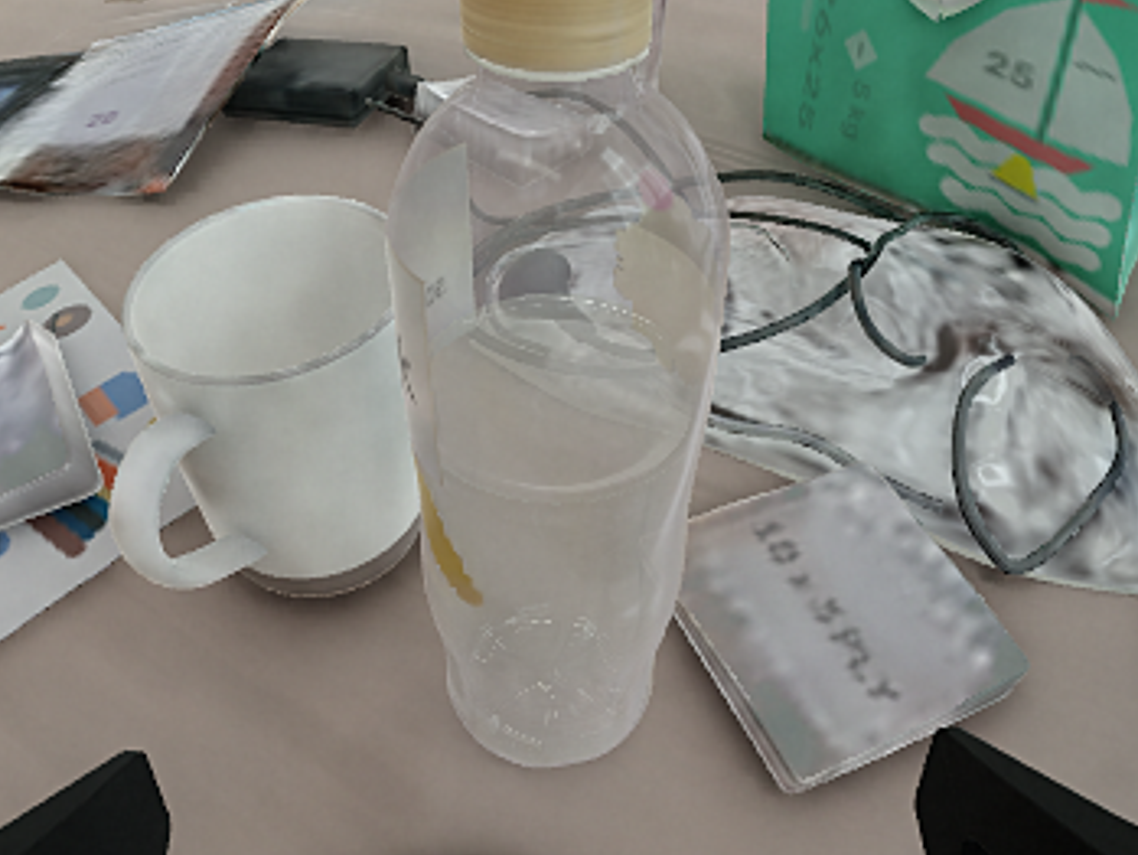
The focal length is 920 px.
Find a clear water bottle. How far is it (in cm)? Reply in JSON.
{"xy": [520, 432], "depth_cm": 15.5}
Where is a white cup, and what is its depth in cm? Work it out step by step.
Position in the image: (259, 341)
Edges: (264, 199), (264, 587)
Apparent span = 587 - 199 = 388 px
Actual span ~ 12.8 cm
Depth = focal length * actual span / apparent span = 920 * 12.8 / 388 = 30.4 cm
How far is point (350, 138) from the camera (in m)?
0.53
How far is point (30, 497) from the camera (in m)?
0.32
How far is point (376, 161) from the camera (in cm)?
50.9
